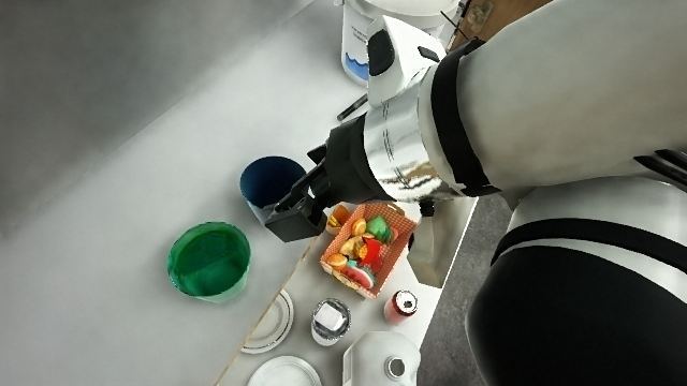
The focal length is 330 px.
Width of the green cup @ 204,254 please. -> 82 mm.
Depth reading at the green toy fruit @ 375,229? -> 962 mm.
